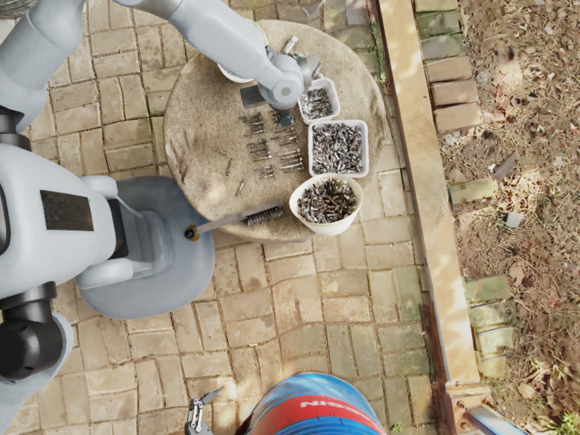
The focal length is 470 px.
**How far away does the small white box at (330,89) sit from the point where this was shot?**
1.21 meters

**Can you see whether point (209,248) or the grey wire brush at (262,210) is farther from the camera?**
Point (209,248)

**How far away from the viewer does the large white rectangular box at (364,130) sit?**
1.20 meters

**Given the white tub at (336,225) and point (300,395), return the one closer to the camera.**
The white tub at (336,225)

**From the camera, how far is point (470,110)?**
2.16 meters

